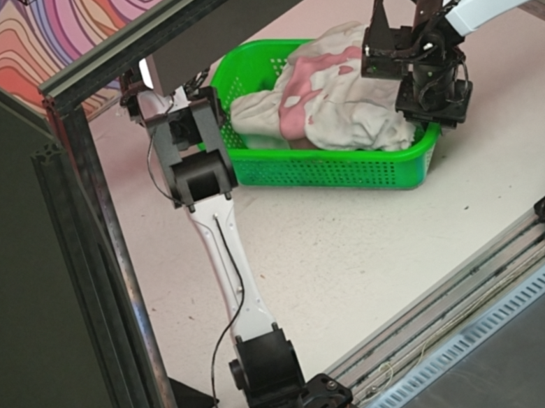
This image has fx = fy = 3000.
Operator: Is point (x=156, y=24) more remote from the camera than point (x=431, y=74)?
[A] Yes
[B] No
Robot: B
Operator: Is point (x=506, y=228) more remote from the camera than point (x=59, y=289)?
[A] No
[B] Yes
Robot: B
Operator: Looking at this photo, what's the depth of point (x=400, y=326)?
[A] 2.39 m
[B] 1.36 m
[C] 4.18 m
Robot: C
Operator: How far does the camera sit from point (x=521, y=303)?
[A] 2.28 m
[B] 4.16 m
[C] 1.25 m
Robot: B
